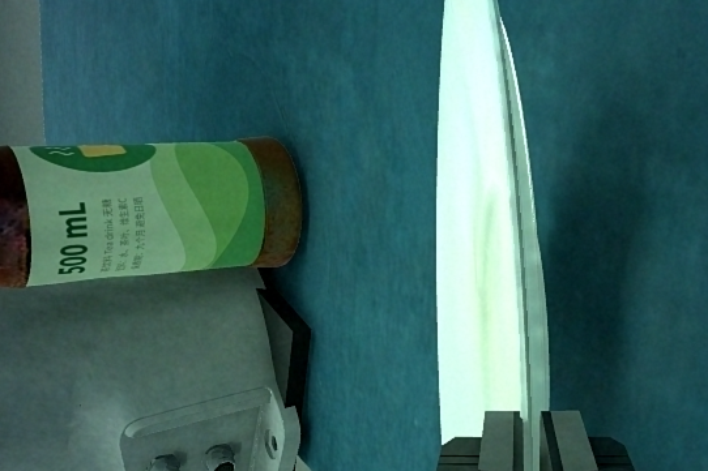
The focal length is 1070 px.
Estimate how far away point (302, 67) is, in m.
0.530
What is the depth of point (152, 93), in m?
0.726
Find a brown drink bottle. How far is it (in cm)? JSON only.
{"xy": [257, 205], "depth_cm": 52.9}
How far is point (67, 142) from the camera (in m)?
0.933
